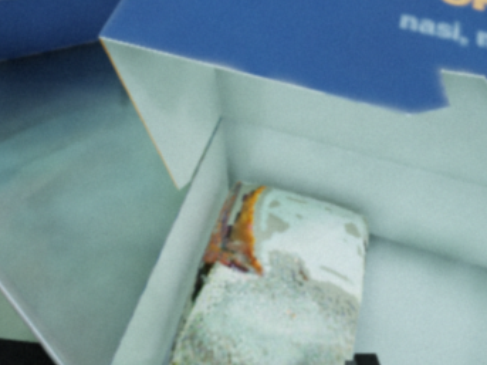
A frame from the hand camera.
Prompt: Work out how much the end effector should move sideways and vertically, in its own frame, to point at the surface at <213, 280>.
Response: Right by 0.005 m, down by 0.036 m

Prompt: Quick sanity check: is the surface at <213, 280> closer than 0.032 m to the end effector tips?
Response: No

